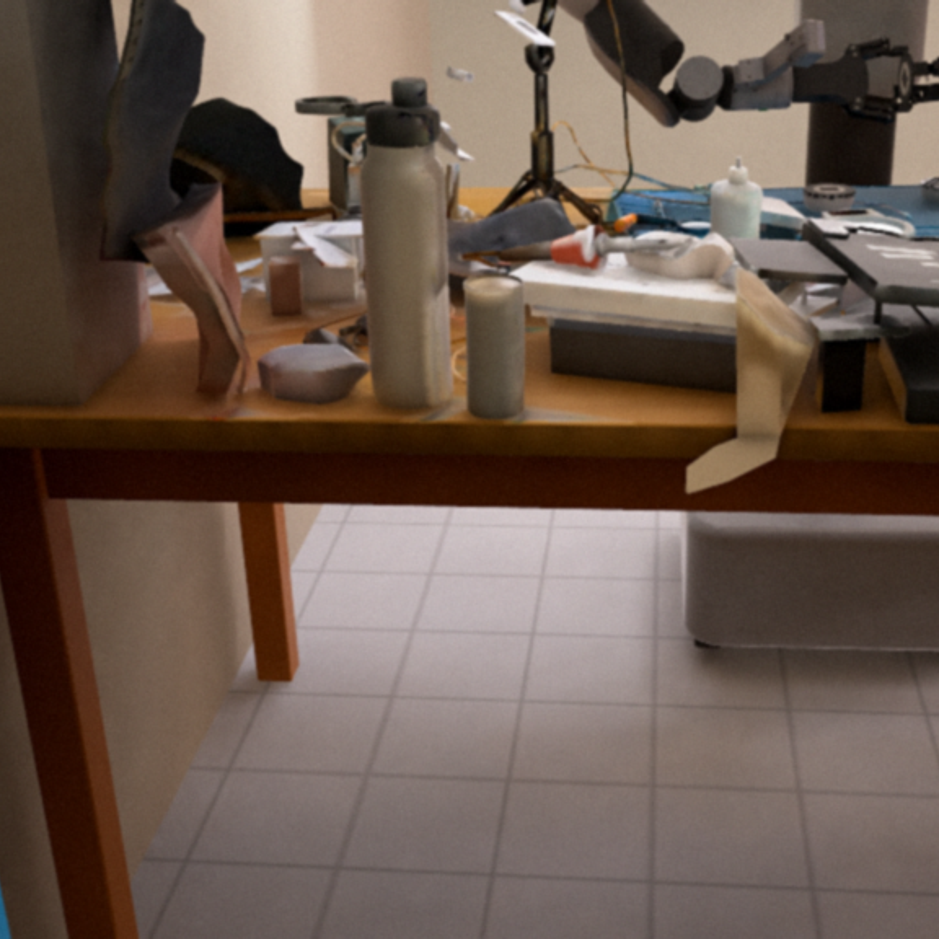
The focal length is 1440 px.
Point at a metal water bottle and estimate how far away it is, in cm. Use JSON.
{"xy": [414, 199], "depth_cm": 119.8}
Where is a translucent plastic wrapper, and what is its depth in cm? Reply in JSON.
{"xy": [320, 379], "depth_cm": 128.1}
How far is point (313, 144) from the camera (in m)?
2.812
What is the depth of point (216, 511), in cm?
222.7
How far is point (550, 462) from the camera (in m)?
1.317
